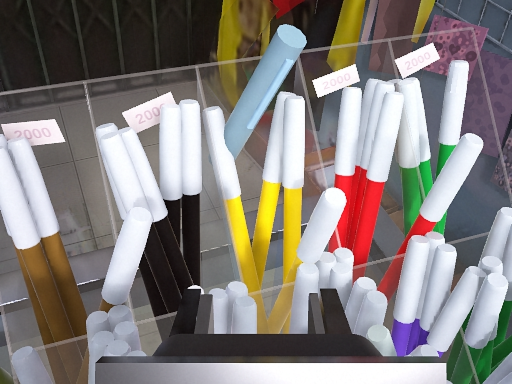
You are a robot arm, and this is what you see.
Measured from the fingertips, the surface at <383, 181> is 13 cm away.
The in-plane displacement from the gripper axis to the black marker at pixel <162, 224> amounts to 4 cm to the left and 2 cm down.
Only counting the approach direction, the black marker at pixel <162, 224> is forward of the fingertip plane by 10 cm.
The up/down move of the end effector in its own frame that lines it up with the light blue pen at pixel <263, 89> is 4 cm up.
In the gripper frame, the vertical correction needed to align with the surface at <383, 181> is 1 cm down.
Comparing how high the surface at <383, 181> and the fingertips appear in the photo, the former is higher.
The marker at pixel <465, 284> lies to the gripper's right.
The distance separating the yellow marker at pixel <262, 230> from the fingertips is 12 cm.
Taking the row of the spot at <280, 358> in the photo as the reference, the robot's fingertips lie above it.
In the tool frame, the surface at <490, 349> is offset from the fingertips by 10 cm to the right, 8 cm down and 8 cm forward.
